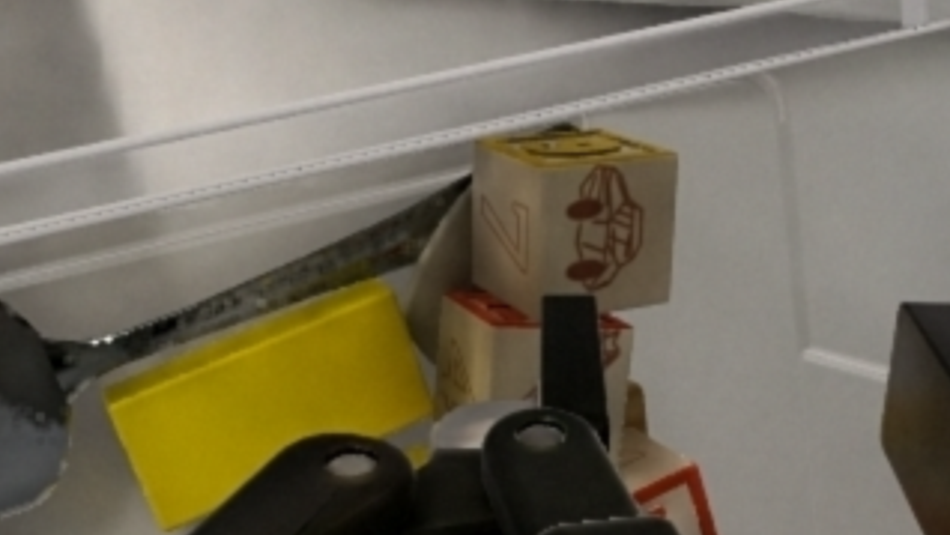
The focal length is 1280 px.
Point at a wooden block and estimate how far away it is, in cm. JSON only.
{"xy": [557, 213], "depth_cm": 23.4}
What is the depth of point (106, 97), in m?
0.24
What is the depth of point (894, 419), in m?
0.17
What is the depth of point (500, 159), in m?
0.24
